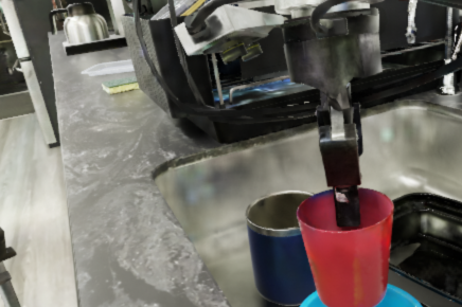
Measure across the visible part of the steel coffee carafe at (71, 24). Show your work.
Real size ≈ 21.2 cm
Edges: (50, 28), (104, 19)
Apparent size = √((104 - 50)² + (28 - 19)²) = 55 px
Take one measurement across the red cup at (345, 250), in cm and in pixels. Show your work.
Real size ≈ 6.5 cm
Edges: (306, 250), (389, 250)
Apparent size = 389 - 306 = 83 px
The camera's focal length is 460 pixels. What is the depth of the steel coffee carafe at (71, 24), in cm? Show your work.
Distance = focal length × real size / apparent size = 460 × 21.2 / 55 = 177.3 cm
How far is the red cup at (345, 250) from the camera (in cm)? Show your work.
Distance = focal length × real size / apparent size = 460 × 6.5 / 83 = 36.0 cm
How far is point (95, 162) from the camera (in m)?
0.566
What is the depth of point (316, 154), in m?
0.651
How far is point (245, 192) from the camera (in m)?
0.616
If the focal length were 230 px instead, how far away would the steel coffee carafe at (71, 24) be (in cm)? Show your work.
Distance = focal length × real size / apparent size = 230 × 21.2 / 55 = 88.7 cm
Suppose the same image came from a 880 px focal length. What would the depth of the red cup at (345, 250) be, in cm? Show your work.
Distance = focal length × real size / apparent size = 880 × 6.5 / 83 = 68.9 cm
